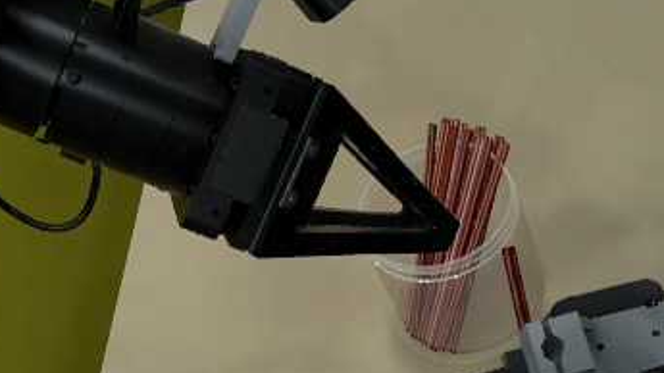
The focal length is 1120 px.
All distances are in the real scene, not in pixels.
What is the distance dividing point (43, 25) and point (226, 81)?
66 mm

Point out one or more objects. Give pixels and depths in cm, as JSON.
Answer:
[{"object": "red straw", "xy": [512, 254], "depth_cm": 46.7}]

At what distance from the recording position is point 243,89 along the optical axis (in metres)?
0.38

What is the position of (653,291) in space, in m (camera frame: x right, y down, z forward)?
(0.113, 0.037, 0.391)

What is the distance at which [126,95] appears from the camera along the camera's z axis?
15.36 inches

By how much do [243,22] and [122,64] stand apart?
45 mm

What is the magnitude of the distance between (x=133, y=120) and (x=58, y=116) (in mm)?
26

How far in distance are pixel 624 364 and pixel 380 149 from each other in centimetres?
11.8

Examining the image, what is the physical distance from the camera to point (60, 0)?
1.286 ft

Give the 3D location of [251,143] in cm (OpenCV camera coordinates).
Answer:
(-2.7, -1.5, 37.8)

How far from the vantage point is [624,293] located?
39.1cm

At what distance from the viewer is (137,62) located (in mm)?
392

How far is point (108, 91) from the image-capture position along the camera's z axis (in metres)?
0.39

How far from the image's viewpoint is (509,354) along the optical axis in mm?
386

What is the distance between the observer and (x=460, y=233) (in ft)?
2.10
